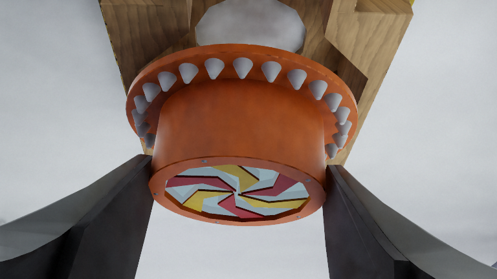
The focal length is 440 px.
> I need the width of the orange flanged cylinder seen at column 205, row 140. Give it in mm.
77 mm or so.
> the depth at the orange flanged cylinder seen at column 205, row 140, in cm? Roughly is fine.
Roughly 12 cm from the viewpoint.
